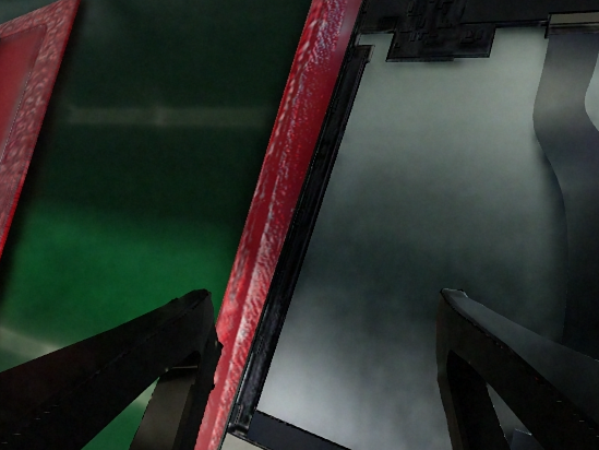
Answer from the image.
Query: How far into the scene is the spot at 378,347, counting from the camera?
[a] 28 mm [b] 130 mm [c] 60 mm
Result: b
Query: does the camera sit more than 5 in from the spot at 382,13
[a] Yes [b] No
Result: a
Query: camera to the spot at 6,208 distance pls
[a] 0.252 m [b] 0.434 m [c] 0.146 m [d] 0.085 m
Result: a
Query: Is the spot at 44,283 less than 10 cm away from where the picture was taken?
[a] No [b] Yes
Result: a
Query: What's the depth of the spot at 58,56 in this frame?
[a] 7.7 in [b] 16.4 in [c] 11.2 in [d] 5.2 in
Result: c
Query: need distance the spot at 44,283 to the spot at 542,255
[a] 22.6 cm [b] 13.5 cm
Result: a
